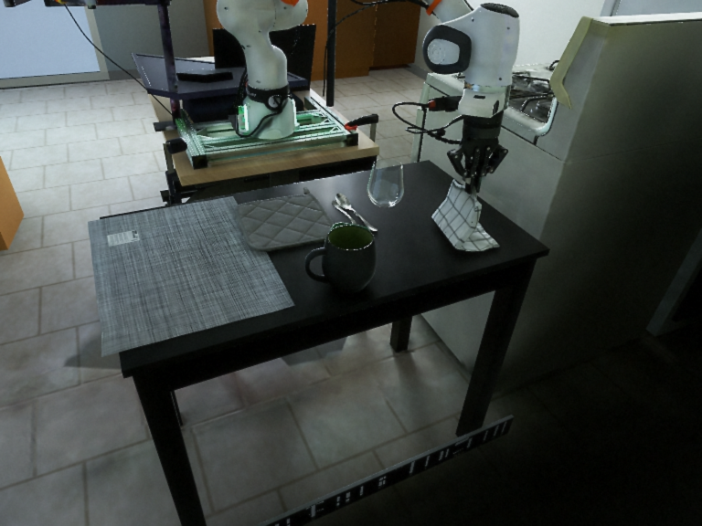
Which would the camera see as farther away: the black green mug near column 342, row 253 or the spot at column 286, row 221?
spot at column 286, row 221
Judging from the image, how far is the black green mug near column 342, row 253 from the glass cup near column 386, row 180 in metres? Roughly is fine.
0.34
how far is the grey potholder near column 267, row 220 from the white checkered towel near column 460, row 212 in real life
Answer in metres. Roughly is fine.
0.44
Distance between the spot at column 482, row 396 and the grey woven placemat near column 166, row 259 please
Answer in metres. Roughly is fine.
0.93
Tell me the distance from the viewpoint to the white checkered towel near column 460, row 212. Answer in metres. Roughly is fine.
1.09
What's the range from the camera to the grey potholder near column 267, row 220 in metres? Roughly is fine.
1.14
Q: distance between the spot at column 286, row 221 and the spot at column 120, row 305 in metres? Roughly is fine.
0.40
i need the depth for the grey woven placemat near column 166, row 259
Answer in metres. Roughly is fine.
1.01
